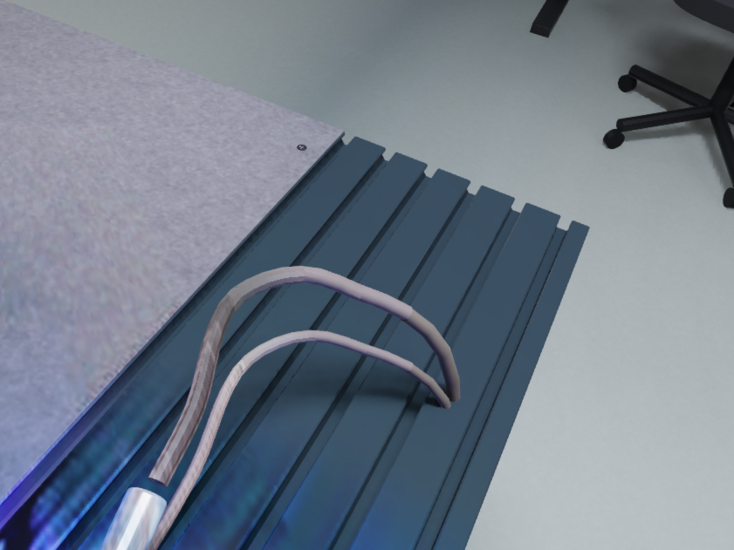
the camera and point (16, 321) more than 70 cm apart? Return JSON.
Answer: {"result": false}
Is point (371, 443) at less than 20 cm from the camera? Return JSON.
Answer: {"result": false}
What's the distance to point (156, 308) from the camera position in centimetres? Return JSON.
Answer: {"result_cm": 54}
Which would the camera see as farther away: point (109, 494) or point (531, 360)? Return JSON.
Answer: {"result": "point (531, 360)"}
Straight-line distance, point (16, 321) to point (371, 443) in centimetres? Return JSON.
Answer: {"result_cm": 26}
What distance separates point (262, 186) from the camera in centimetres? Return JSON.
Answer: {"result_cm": 66}
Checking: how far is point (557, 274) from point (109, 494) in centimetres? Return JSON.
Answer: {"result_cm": 39}
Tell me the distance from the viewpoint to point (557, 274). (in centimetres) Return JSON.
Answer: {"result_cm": 63}
